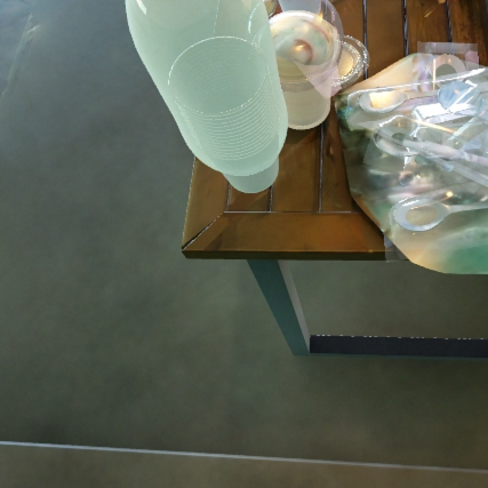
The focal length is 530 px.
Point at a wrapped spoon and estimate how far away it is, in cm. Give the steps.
Position in the image: (439, 138)
Edges: (464, 169), (476, 123)
Apparent size = √((476 − 464)² + (169 − 123)²) = 48 px
True size ≈ 4.9 cm
Depth = focal length × true size ÷ apparent size = 530 × 4.9 ÷ 48 = 54.1 cm
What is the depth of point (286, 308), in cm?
86.5
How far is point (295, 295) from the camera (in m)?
0.89
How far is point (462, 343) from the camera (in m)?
1.17
